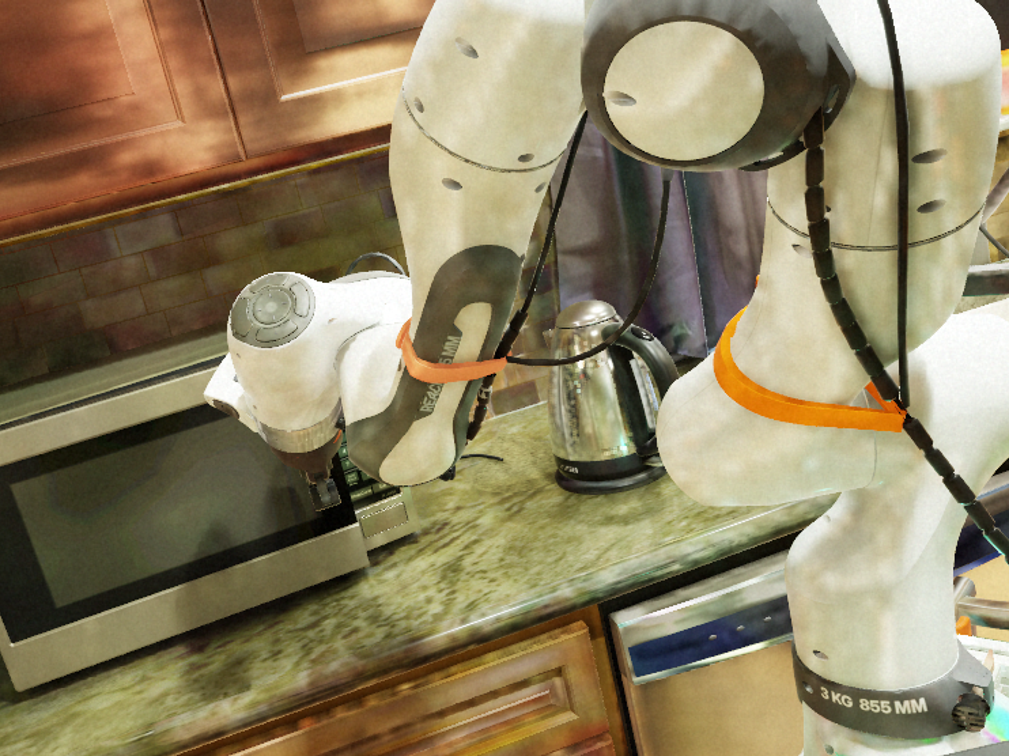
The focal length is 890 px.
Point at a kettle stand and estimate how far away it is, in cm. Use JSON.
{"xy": [596, 487], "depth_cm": 116.7}
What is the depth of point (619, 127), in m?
0.417
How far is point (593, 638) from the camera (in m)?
1.011
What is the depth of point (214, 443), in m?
1.016
